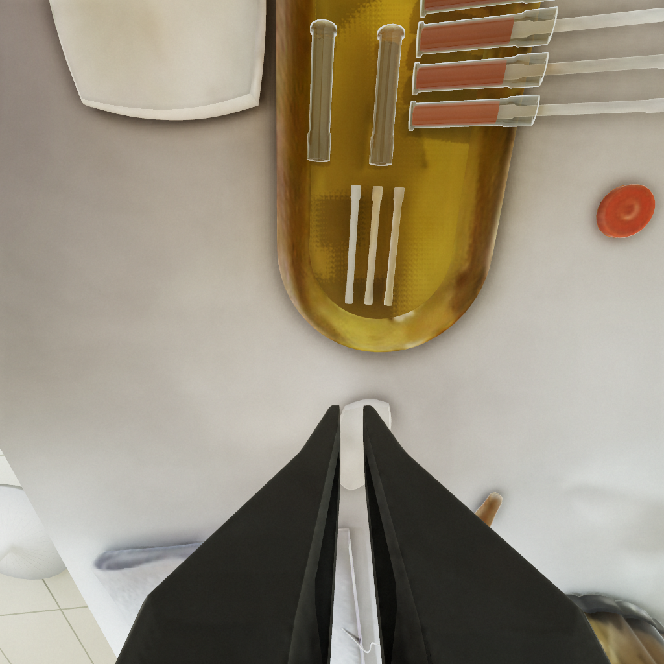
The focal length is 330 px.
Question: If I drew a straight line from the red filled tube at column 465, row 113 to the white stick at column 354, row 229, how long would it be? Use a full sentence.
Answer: The estimated distance from the white stick at column 354, row 229 to the red filled tube at column 465, row 113 is 56 millimeters.

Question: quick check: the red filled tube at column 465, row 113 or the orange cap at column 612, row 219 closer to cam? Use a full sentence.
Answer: Between the red filled tube at column 465, row 113 and the orange cap at column 612, row 219, the one more in the foreground is the red filled tube.

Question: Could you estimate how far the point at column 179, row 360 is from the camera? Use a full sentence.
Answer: Along the camera's viewing axis, the point at column 179, row 360 is 168 millimeters out.

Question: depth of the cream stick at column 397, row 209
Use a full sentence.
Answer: In this image, the depth of the cream stick at column 397, row 209 is roughly 138 millimeters.

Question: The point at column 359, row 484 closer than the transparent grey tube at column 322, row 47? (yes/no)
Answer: no

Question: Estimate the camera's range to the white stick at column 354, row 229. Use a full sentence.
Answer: The scene depth at the white stick at column 354, row 229 is 141 millimeters.

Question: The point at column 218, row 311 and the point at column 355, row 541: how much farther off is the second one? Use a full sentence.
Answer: The point at column 355, row 541 sits deeper in the scene than the point at column 218, row 311, by 43 millimeters.

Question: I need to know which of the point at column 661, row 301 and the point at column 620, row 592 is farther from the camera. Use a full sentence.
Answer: Between the point at column 661, row 301 and the point at column 620, row 592, the object deeper in the scene is the point at column 620, row 592.

